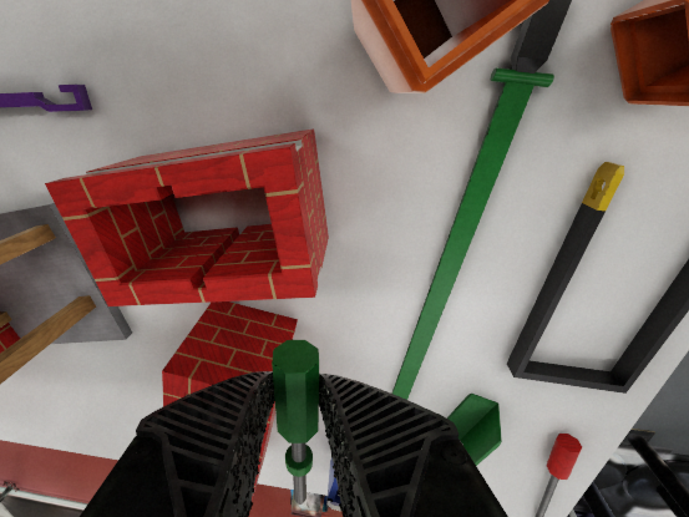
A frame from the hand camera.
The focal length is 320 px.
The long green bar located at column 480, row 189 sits 0.20 meters from the camera.
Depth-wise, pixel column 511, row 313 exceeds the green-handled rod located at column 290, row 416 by 0.14 meters.
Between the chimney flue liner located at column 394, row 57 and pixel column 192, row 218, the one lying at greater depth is pixel column 192, row 218.
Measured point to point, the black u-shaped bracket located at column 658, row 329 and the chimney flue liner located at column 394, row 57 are 0.25 meters apart.
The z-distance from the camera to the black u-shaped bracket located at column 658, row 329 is 0.23 meters.
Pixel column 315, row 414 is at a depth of 0.12 meters.
